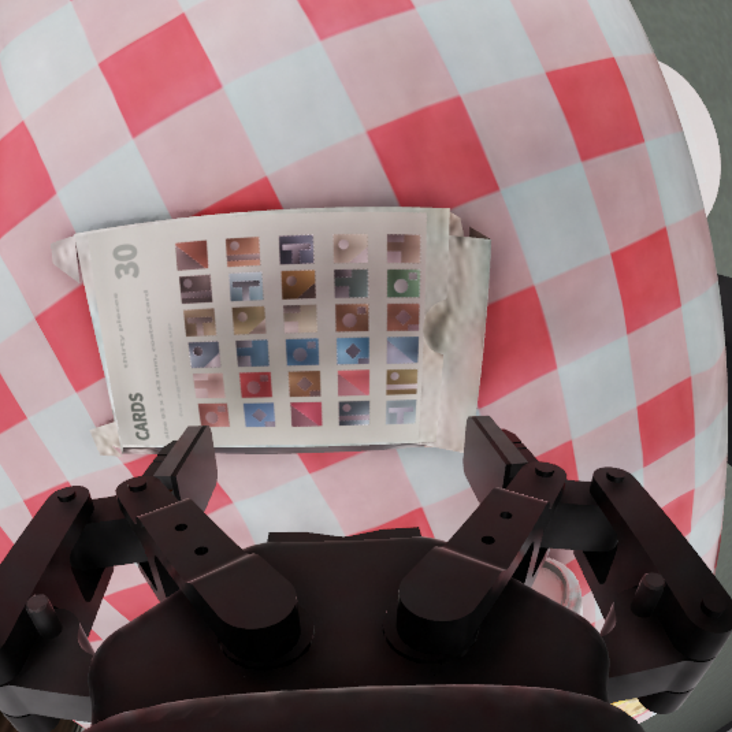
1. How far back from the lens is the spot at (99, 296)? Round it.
0.16 metres.
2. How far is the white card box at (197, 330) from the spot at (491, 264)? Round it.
0.12 metres.
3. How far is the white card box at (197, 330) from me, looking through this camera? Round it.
0.17 metres.
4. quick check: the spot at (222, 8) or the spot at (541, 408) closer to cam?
The spot at (222, 8).
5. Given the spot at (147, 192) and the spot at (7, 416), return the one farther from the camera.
The spot at (7, 416).
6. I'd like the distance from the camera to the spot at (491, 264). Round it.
0.17 metres.
